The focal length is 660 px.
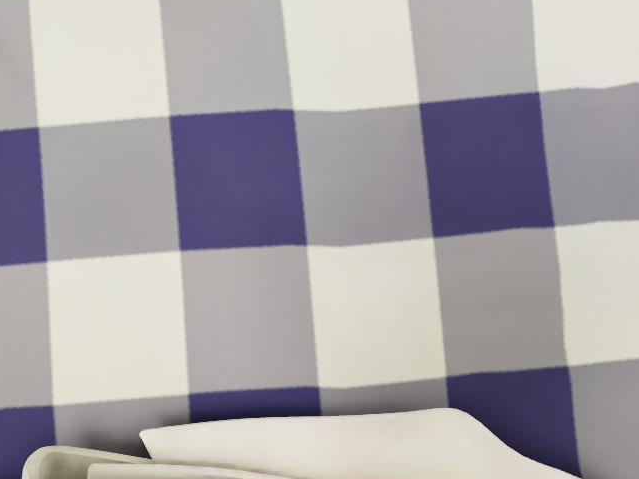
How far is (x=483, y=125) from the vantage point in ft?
0.684

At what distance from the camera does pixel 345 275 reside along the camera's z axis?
0.204m

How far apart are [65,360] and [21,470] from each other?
0.035 m

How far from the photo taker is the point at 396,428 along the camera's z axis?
0.578 feet

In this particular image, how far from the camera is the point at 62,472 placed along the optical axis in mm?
179

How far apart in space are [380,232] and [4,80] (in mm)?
127

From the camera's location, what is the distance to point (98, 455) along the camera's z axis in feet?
0.602

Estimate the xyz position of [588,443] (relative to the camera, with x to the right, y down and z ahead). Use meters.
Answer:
(0.083, 0.063, 0.203)

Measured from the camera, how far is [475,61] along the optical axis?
0.210 m

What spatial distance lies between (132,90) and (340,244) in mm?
81

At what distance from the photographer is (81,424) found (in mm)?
199

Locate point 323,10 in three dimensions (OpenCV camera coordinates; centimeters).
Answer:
(0.1, -7.3, 21.0)

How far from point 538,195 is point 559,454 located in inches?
3.17

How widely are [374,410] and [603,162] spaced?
0.106 meters

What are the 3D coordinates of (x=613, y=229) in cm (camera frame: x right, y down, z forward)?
(9.3, -0.3, 20.7)

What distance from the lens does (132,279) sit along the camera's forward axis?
20.3 centimetres

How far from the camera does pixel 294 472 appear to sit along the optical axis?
0.183 metres

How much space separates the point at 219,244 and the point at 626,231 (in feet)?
0.420
